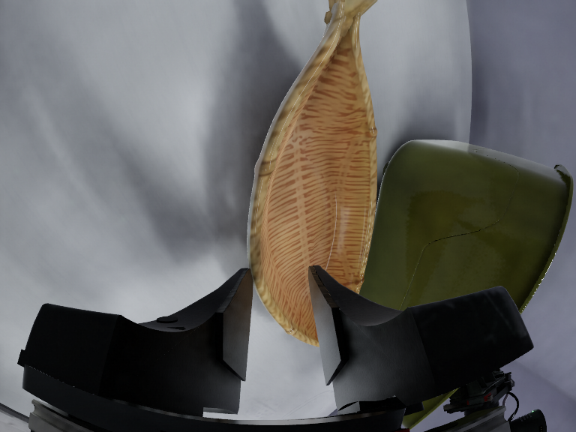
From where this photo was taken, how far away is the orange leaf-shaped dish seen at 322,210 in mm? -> 194 mm
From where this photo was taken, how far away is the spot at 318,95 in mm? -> 127 mm
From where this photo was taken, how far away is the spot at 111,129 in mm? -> 95 mm
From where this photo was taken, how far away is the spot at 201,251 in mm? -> 152 mm
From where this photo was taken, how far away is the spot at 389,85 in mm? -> 194 mm
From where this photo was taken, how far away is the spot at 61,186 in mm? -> 88 mm
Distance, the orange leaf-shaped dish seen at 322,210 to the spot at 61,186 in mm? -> 170 mm
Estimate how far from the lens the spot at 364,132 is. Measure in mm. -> 149 mm
